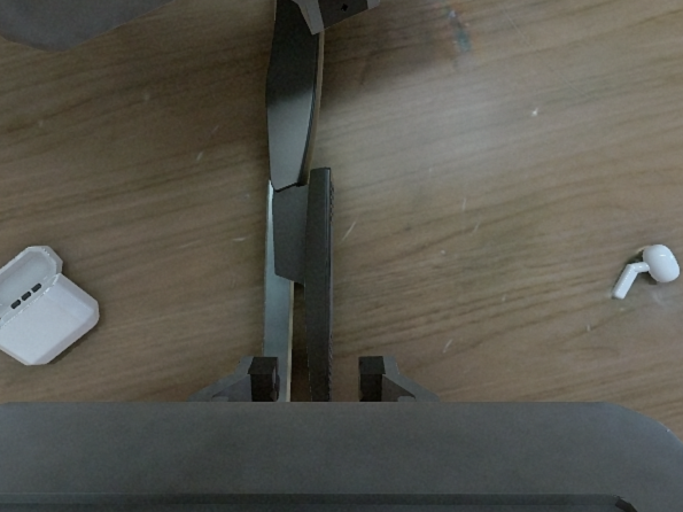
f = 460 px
Input: The white earbud case @ <62, 311> — depth in m? A rough figure will do.
Output: Approximately 0.25 m.
Input: Depth of the point at <115, 354> from the viewer in m? A rough figure will do.
Output: Somewhere near 0.27 m.
Input: From the point at <502, 420>, how far is the white earbud case @ <62, 311> in m? A rough figure will do.
Output: About 0.23 m, straight-line.
Input: Estimate depth: the point at <235, 324>. Report lengths in m. A rough figure will do.
Output: It's about 0.27 m away.
Input: Can you estimate how far the point at <130, 315> is from the point at <277, 62> in m? A rough figure will do.
Output: Best guess: 0.17 m.
Input: what depth is the point at <533, 140> at
Report lengths in m. A rough figure will do.
Output: Roughly 0.27 m.
Input: More than 0.2 m between the camera and the point at <130, 315>? Yes or no?
Output: Yes.
Input: Depth reading at the point at <413, 414> in m? A rough figure will do.
Output: It's roughly 0.13 m from the lens.
